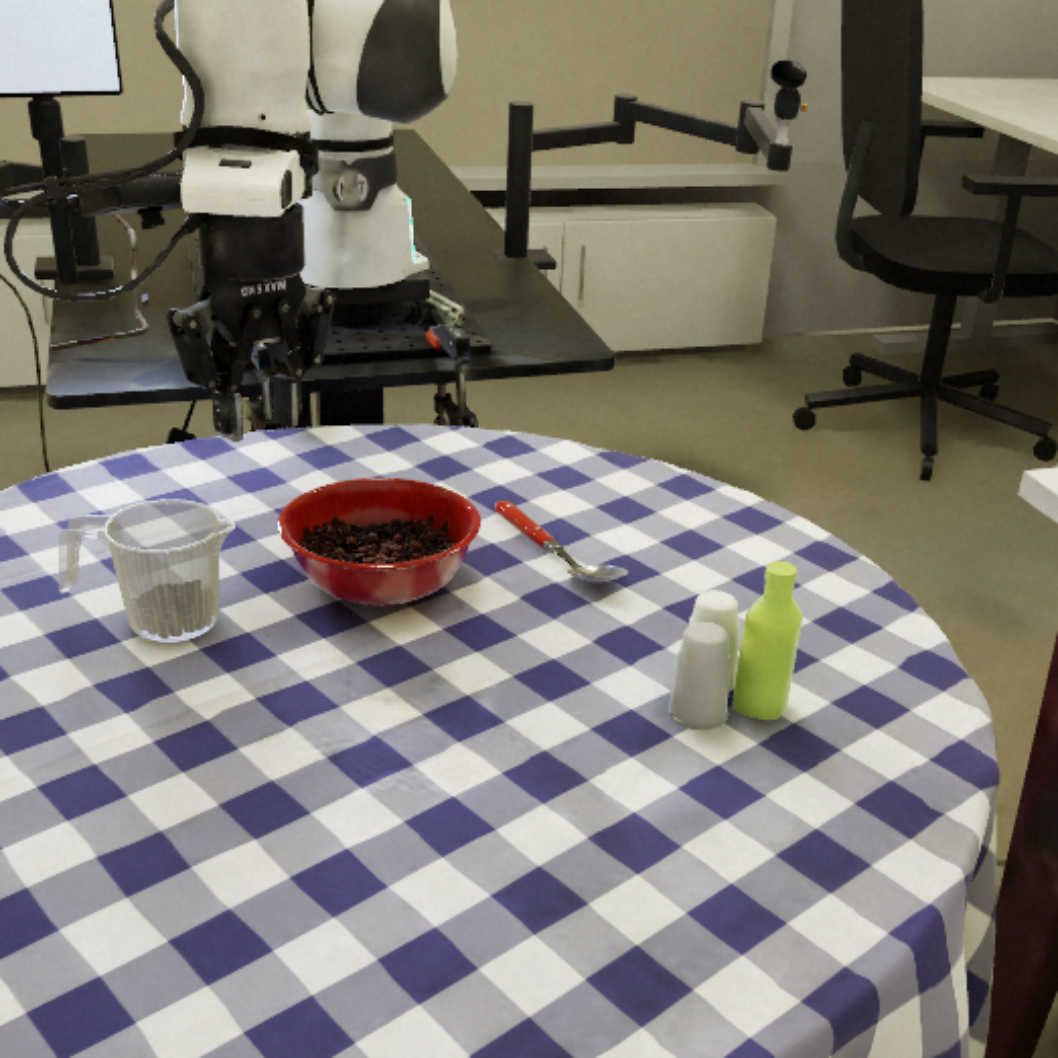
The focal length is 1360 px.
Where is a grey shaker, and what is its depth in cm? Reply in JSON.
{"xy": [690, 692], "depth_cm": 96.0}
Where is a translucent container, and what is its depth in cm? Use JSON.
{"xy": [144, 542], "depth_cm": 105.2}
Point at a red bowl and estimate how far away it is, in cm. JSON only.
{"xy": [424, 576], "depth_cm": 106.7}
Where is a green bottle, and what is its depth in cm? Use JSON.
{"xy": [775, 615], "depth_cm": 94.6}
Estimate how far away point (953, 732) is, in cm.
98.9
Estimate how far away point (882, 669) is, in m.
1.057
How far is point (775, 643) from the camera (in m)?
0.951
